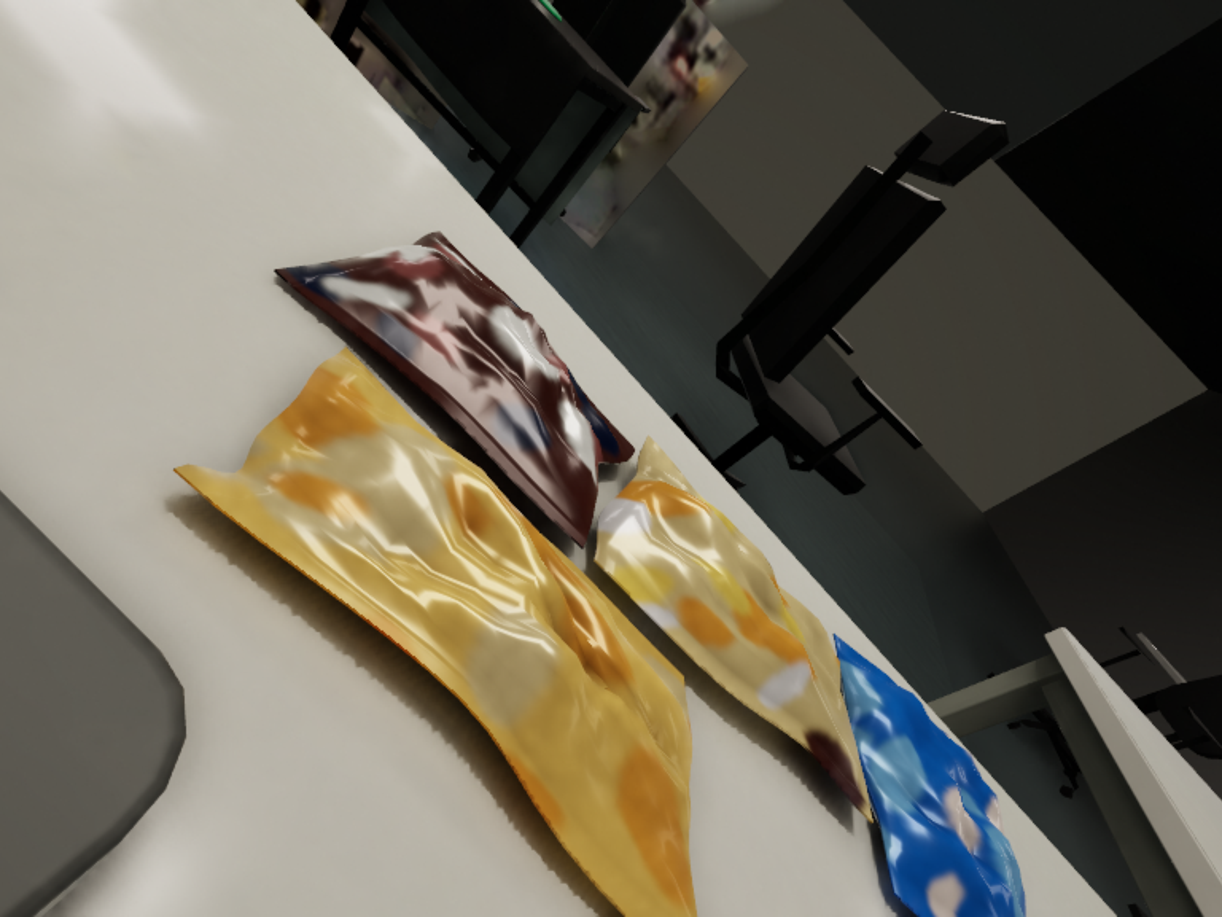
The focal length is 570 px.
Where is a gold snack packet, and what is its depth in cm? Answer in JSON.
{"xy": [519, 615], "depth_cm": 10.1}
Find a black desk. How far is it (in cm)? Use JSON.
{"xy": [554, 109], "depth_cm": 146.6}
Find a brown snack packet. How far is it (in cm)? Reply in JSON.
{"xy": [454, 316], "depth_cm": 15.1}
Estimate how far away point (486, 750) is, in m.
0.097
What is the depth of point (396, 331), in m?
0.142
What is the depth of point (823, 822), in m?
0.148
